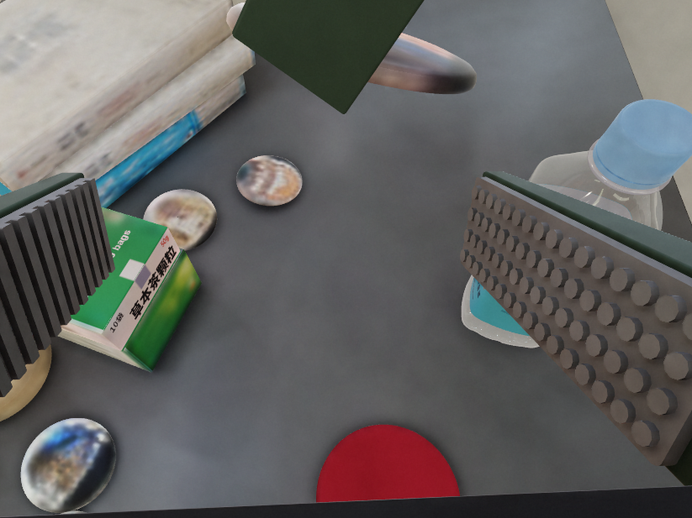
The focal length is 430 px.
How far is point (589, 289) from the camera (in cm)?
6.4
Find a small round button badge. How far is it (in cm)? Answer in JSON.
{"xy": [58, 456], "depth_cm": 27.7}
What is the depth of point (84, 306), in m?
0.247
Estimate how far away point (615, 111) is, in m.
0.404
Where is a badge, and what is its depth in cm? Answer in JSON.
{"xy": [282, 188], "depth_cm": 36.7}
